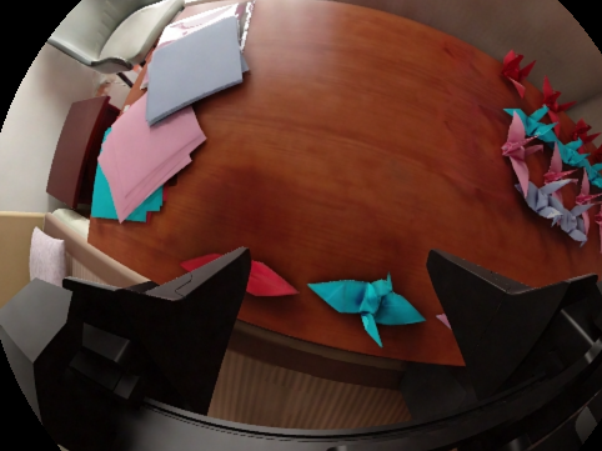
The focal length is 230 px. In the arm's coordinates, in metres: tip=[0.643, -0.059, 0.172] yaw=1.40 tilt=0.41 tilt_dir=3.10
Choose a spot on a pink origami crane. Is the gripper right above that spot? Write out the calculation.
Pink origami crane: pixel (516, 146)
Spot straight below the gripper: (335, 244)
Error right in the picture ≈ 0.232 m
Error up in the picture ≈ 0.126 m
Picture right, in the arm's axes = (cos(yaw), sin(yaw)) = (cos(1.40), sin(1.40)) = (0.170, 0.985)
Picture up, in the arm's axes = (-sin(yaw), cos(yaw)) = (-0.985, 0.170)
Move = error right × picture right + error up × picture up = 0.232 × (0.170, 0.985) + 0.126 × (-0.985, 0.170) = (-0.085, 0.250) m
Target = tip + move = (0.643, -0.059) + (-0.085, 0.250) = (0.558, 0.191) m
Distance to move = √((-0.085)² + 0.250²) = 0.264 m
Lined up (within 0.02 m)? 0.264 ≥ 0.02, so no
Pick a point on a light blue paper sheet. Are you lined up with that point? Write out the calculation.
Light blue paper sheet: pixel (177, 80)
Spot straight below the gripper: (335, 244)
Error right in the picture ≈ -0.215 m
Error up in the picture ≈ 0.222 m
Picture right, in the arm's axes = (cos(yaw), sin(yaw)) = (cos(1.40), sin(1.40)) = (0.170, 0.985)
Picture up, in the arm's axes = (-sin(yaw), cos(yaw)) = (-0.985, 0.170)
Move = error right × picture right + error up × picture up = -0.215 × (0.170, 0.985) + 0.222 × (-0.985, 0.170) = (-0.255, -0.174) m
Target = tip + move = (0.643, -0.059) + (-0.255, -0.174) = (0.388, -0.233) m
Distance to move = √((-0.255)² + (-0.174)²) = 0.309 m
Lined up (within 0.02 m)? 0.309 ≥ 0.02, so no
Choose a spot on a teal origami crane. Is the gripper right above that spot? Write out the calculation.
Teal origami crane: pixel (364, 296)
Spot straight below the gripper: (335, 244)
Error right in the picture ≈ 0.030 m
Error up in the picture ≈ -0.052 m
Picture right, in the arm's axes = (cos(yaw), sin(yaw)) = (cos(1.40), sin(1.40)) = (0.170, 0.985)
Picture up, in the arm's axes = (-sin(yaw), cos(yaw)) = (-0.985, 0.170)
Move = error right × picture right + error up × picture up = 0.030 × (0.170, 0.985) + (-0.052) × (-0.985, 0.170) = (0.056, 0.021) m
Target = tip + move = (0.643, -0.059) + (0.056, 0.021) = (0.699, -0.038) m
Distance to move = √(0.056² + 0.021²) = 0.060 m
Lined up (within 0.02 m)? 0.060 ≥ 0.02, so no
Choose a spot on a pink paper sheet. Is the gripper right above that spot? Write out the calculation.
Pink paper sheet: pixel (130, 144)
Spot straight below the gripper: (335, 244)
Error right in the picture ≈ -0.294 m
Error up in the picture ≈ 0.138 m
Picture right, in the arm's axes = (cos(yaw), sin(yaw)) = (cos(1.40), sin(1.40)) = (0.170, 0.985)
Picture up, in the arm's axes = (-sin(yaw), cos(yaw)) = (-0.985, 0.170)
Move = error right × picture right + error up × picture up = -0.294 × (0.170, 0.985) + 0.138 × (-0.985, 0.170) = (-0.186, -0.266) m
Target = tip + move = (0.643, -0.059) + (-0.186, -0.266) = (0.457, -0.325) m
Distance to move = √((-0.186)² + (-0.266)²) = 0.325 m
Lined up (within 0.02 m)? 0.325 ≥ 0.02, so no
